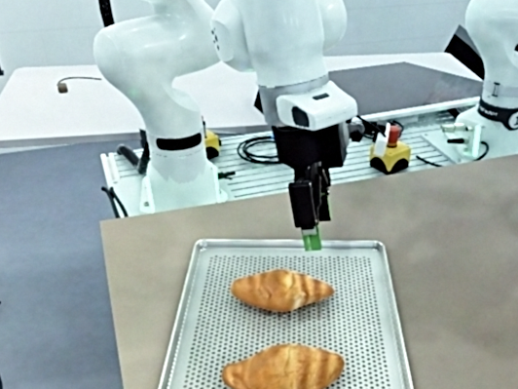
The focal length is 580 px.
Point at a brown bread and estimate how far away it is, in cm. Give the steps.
Position in the image: (267, 291)
Opposite edges: (230, 290), (334, 290)
Size in the image = 334 - 230 = 104 px
Real size ≈ 14.9 cm
Depth = focal length · real size / size in the image = 580 · 14.9 / 104 = 83.1 cm
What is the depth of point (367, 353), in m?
0.772
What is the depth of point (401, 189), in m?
1.133
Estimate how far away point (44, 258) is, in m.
2.383
